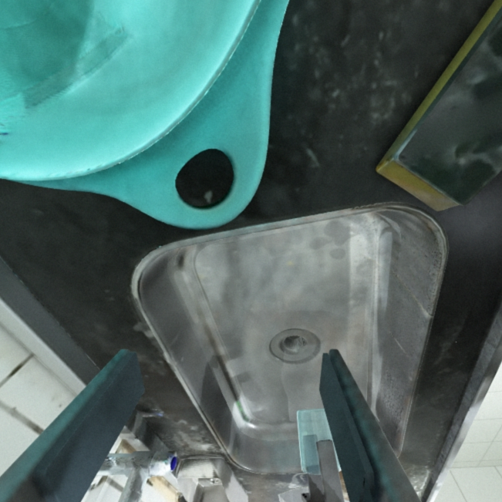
To aim at the point at (200, 379), must I shift up or down in what my camera sees?

Down.

To aim at the chrome tap near (139, 466), must I shift up or down in what my camera sees?

Down.

To aim at the faucet fitting near (161, 467), must I shift up or down in what my camera sees?

Down.

To aim at the point at (19, 43), must I shift up or down in what my camera sees?

Up.

Tell me how much farther the gripper must advance to line up with the faucet fitting near (161, 467).

120 mm.

Is the chrome tap near (139, 466) still farther away than 50 mm along the line the tool tip is pointing?

Yes.

What's the left-right separation from the fingertips to the chrome tap near (139, 466)?

Left 150 mm.

What distance is the steel sink near (166, 329) from the robot's fingertips?

236 mm.

